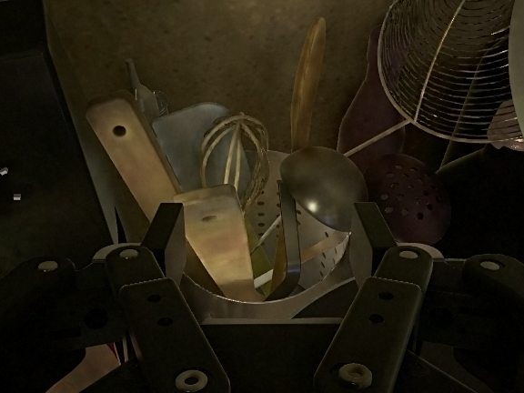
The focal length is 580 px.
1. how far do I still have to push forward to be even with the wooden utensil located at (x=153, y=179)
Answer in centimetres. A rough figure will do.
Around 13 centimetres
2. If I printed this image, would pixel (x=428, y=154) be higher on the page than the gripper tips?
Yes
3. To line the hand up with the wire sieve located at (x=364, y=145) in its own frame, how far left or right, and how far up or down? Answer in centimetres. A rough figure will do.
6 centimetres right / 2 centimetres down
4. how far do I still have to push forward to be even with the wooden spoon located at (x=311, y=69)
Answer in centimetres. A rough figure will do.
Around 18 centimetres
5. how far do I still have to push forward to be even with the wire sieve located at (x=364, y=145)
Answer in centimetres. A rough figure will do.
Around 18 centimetres
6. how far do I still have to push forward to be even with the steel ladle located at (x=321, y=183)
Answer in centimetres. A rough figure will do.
Around 12 centimetres
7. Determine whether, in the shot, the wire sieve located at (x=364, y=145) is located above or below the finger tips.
Above
